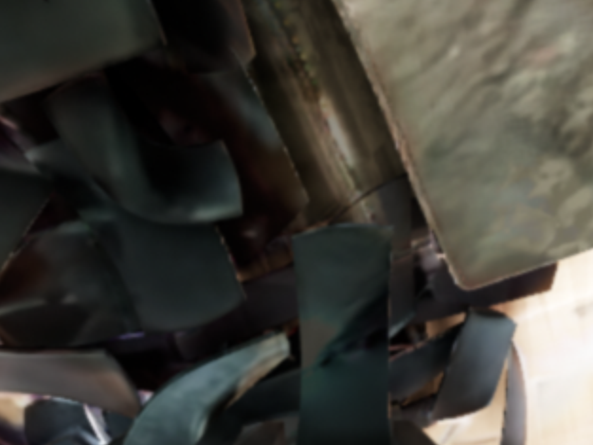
Which one is farther, camera-wise: the surface at (298, 74) or the curved strip at (154, 436)?
A) the surface at (298, 74)
B) the curved strip at (154, 436)
B) the curved strip at (154, 436)
So how far away from us is the surface at (444, 275) in this picture?
A) 3.2 in
B) 5.5 in
B) 5.5 in
I'd like the distance from the camera to the surface at (175, 71).
A) 0.7 in
B) 3.5 in
C) 1.2 in
D) 2.1 in
B) 3.5 in
